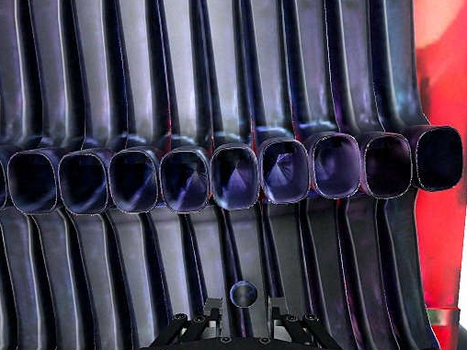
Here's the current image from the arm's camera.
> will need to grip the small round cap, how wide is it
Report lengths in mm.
Somewhere near 17mm.
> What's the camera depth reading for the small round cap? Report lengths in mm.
The camera is 220mm from the small round cap.
